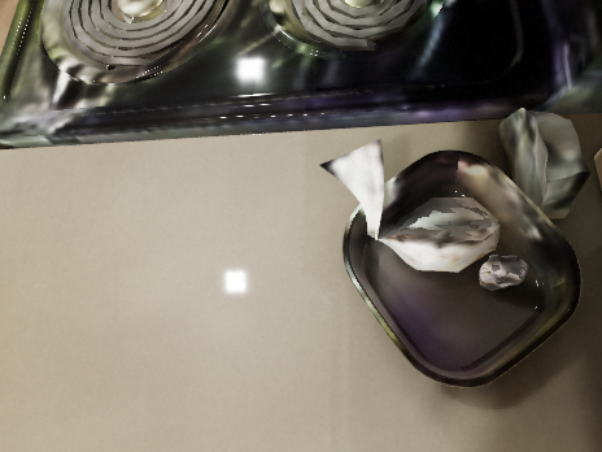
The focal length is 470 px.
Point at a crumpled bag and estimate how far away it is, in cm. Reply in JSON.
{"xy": [539, 161], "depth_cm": 33.5}
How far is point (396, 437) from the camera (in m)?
0.332
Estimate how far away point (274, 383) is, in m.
0.359
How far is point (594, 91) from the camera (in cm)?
38.7
